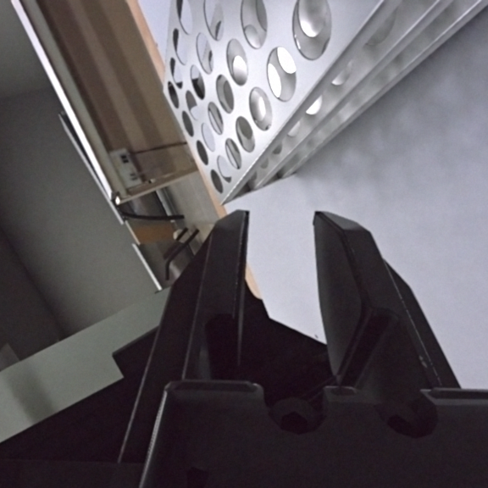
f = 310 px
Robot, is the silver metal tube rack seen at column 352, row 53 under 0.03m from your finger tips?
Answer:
no
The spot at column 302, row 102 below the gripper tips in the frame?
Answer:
No.
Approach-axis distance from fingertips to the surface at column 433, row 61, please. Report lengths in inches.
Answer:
About 2.9in.
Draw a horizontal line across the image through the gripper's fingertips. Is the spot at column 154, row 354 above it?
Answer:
No.
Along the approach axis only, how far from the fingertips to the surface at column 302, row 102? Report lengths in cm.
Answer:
3.3cm more.
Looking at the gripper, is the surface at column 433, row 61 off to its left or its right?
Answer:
Right, no doubt.
